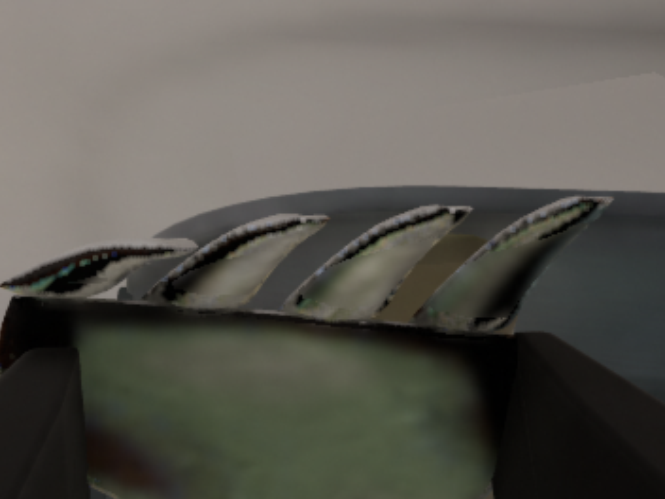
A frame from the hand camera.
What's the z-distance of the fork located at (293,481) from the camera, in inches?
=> The camera is 4 in from the fork located at (293,481).
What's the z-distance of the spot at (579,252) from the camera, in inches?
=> The camera is 6 in from the spot at (579,252).
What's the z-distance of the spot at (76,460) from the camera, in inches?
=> The camera is 4 in from the spot at (76,460).
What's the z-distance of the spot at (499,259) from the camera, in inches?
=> The camera is 4 in from the spot at (499,259).
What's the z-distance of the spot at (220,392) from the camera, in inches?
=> The camera is 4 in from the spot at (220,392).
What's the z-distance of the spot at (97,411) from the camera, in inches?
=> The camera is 4 in from the spot at (97,411).
